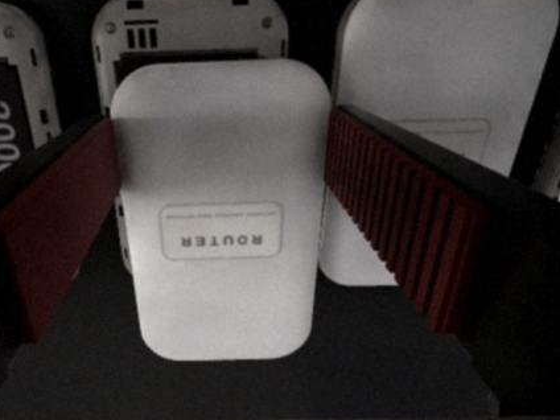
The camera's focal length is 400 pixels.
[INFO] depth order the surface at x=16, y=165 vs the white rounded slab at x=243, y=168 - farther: The white rounded slab at x=243, y=168
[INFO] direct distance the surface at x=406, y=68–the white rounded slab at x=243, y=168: 6.0 centimeters
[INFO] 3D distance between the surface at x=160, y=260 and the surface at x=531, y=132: 14.7 centimeters
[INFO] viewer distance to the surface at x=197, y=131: 11.1 centimeters
